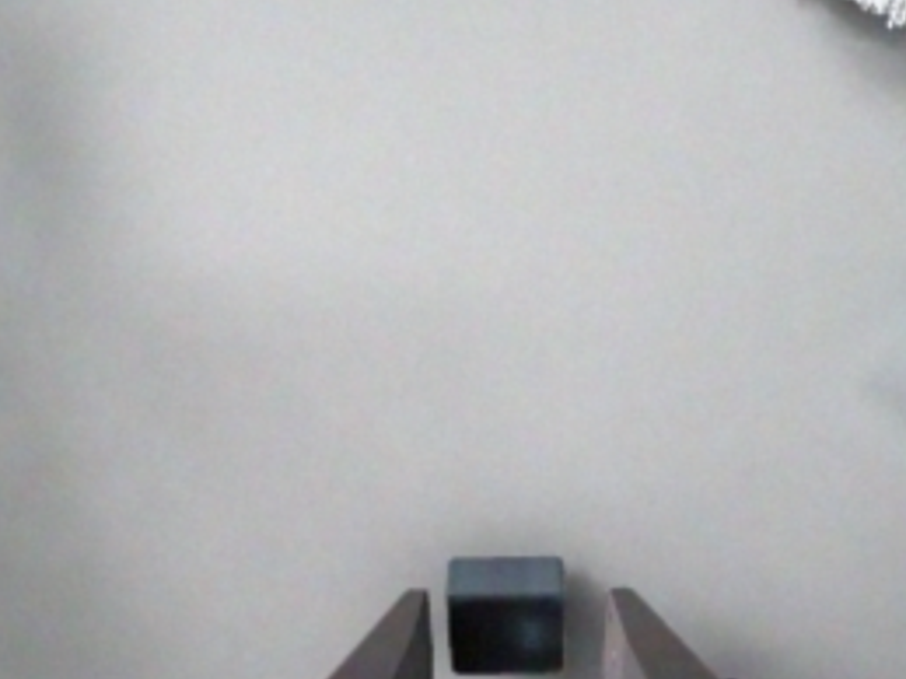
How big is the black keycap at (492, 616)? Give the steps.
True size ~ 1.6 cm
Edge pixels: (447, 616), (565, 616)
Size in the image = 565 - 447 = 118 px
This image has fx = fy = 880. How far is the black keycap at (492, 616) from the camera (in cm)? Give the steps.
Depth = focal length * true size / size in the image = 880 * 1.6 / 118 = 11.9 cm
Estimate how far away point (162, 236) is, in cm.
10.2
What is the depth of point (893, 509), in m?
0.115
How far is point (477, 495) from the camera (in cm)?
11.5
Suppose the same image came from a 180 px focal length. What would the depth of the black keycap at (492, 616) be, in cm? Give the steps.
Depth = focal length * true size / size in the image = 180 * 1.6 / 118 = 2.4 cm
